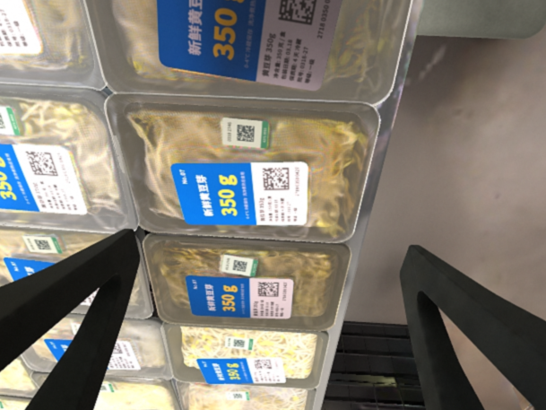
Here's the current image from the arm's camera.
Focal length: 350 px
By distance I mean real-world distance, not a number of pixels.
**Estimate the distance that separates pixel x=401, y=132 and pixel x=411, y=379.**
1037 mm

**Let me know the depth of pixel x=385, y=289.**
1564 mm

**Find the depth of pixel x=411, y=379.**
1472 mm

